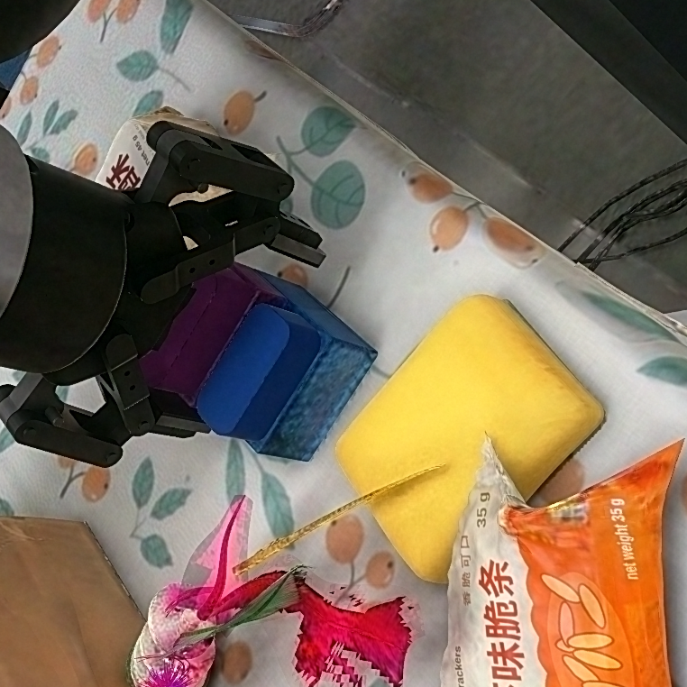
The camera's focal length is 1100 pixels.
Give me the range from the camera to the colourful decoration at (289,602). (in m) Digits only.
0.424
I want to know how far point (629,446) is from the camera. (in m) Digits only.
0.419
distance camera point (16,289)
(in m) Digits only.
0.351
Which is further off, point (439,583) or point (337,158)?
point (337,158)
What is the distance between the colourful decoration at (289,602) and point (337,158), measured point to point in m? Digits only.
0.219
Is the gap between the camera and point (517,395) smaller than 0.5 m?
yes
